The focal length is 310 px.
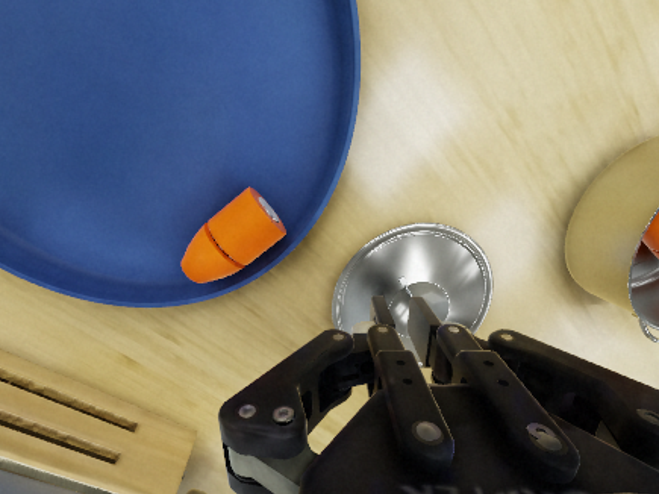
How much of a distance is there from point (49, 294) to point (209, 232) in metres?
0.127

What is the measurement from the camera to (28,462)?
0.157 m

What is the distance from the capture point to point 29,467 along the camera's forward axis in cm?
15.6

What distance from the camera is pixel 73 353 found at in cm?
20.9

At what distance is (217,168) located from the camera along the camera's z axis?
0.186 metres

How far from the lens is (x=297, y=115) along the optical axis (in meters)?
0.184

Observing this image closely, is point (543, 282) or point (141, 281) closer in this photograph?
point (141, 281)

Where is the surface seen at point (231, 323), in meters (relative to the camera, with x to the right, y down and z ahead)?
(-0.071, 0.059, 0.216)

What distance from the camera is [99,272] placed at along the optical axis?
0.193 metres

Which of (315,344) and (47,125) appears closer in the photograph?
(315,344)

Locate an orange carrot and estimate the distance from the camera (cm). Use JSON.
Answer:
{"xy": [238, 249], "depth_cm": 16.7}

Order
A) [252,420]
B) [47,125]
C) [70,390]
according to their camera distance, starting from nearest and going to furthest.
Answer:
[252,420], [47,125], [70,390]

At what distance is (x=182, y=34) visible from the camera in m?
0.170

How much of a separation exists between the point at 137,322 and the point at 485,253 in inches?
9.91

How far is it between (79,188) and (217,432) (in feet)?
0.679

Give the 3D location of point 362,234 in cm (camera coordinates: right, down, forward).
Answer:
(2.2, -0.4, 20.9)

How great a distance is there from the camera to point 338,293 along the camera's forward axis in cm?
21.2

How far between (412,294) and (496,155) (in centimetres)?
10.2
